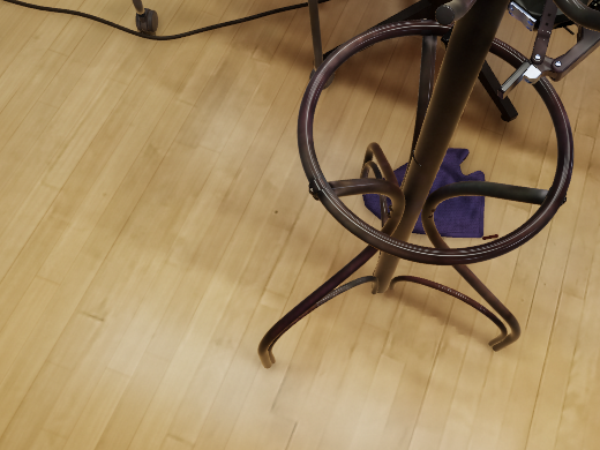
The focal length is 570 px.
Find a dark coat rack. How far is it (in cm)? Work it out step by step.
Pixel: (433, 129)
Edges: (298, 150), (565, 196)
Size in pixels = sqrt((565 - 298)^2 + (196 - 150)^2) = 271 px
Physical size ≈ 30.3 cm
Distance from the camera = focal length * physical size / size in pixels = 570 * 30.3 / 271 = 63.7 cm
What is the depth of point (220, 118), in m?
1.425
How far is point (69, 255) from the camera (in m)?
1.257
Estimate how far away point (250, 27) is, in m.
1.541
